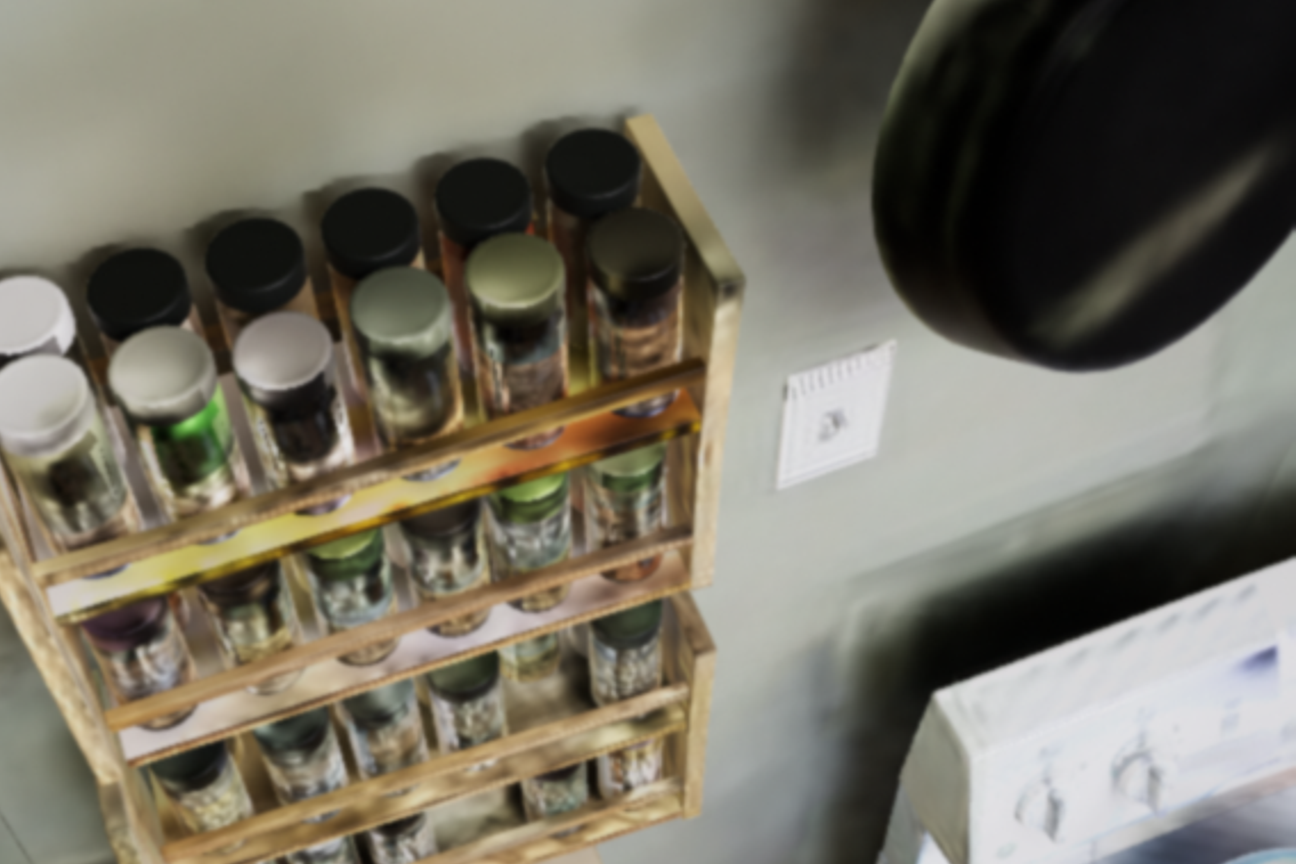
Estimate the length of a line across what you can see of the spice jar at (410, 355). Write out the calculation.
True size ~ 3.9 cm
Opposite edges: (360, 366), (453, 346)
Size in the image = sqrt((453 - 360)**2 + (366 - 346)**2) = 95 px
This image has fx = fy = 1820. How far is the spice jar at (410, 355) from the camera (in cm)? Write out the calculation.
Distance = focal length * true size / size in the image = 1820 * 3.9 / 95 = 74.7 cm
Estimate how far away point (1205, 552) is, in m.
1.45
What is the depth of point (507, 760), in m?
1.03
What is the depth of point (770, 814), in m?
1.53
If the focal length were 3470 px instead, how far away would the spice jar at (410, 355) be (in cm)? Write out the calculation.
Distance = focal length * true size / size in the image = 3470 * 3.9 / 95 = 142.5 cm
